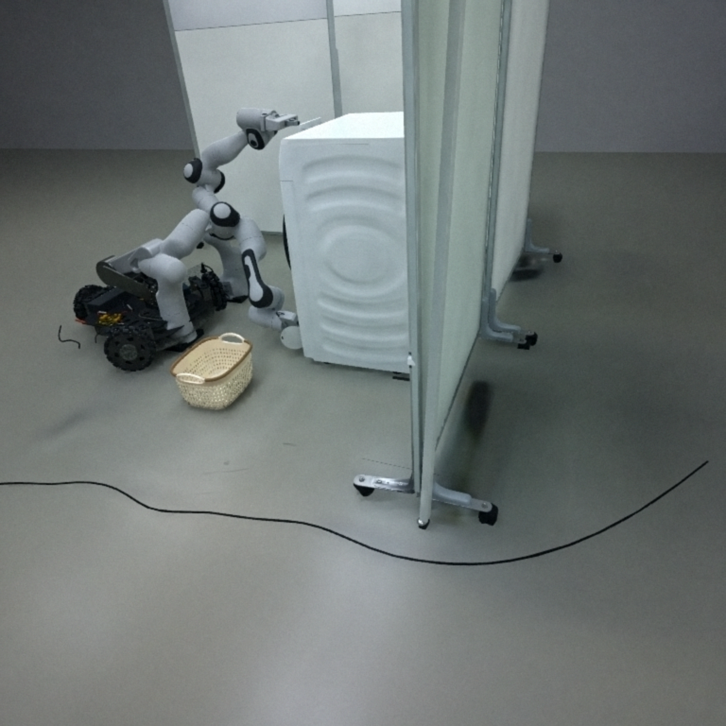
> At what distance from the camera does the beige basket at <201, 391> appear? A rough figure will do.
roughly 1.9 metres
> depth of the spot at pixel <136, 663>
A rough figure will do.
roughly 1.2 metres
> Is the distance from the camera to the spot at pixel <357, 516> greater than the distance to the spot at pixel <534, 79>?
no
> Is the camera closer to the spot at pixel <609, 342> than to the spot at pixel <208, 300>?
yes
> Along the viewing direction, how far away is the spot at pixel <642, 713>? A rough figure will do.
roughly 1.0 metres
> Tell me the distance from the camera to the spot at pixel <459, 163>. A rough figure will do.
roughly 1.4 metres
